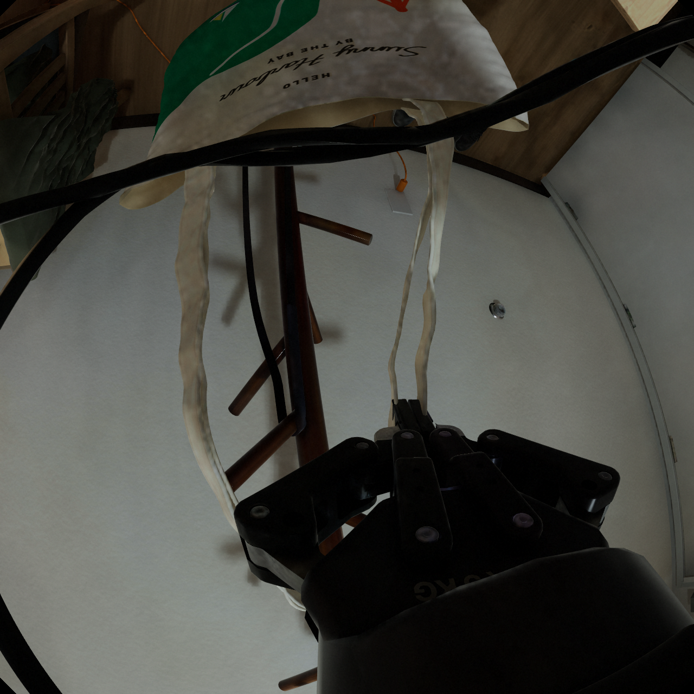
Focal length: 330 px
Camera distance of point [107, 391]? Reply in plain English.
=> 51.3cm from the camera.
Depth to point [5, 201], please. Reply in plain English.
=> The depth is 27.1cm.
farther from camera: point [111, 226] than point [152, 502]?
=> Yes.
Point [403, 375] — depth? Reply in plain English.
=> Roughly 71.6cm from the viewpoint.
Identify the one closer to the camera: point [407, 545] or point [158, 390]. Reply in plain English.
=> Point [407, 545] is closer to the camera.
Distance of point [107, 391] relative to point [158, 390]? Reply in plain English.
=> Just about 10.9cm.
